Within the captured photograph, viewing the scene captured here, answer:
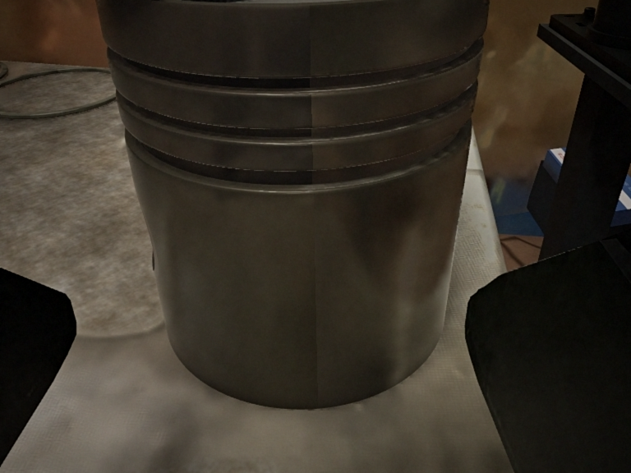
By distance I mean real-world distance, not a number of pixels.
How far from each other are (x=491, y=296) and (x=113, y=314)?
0.158 m

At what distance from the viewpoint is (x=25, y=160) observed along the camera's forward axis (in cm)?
33.3

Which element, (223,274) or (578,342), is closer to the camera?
(578,342)

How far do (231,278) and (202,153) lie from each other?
3.6cm

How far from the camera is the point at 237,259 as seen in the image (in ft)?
0.482

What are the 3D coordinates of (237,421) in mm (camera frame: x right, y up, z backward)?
(-24, -57, -173)

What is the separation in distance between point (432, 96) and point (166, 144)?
65 millimetres

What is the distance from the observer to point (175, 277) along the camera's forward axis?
0.165m

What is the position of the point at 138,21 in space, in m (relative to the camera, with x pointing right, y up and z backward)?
(-0.039, 0.047, -0.123)

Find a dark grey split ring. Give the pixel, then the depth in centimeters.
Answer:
[89,107], 40.0 centimeters

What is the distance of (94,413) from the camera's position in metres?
0.177

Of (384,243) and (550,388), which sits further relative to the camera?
(384,243)

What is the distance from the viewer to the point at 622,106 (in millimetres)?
475

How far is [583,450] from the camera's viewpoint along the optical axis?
0.233 feet

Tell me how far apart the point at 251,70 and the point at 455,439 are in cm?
12.1

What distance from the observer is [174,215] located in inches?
5.89

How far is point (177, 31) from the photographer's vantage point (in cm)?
11.8

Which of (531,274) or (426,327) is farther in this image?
(426,327)
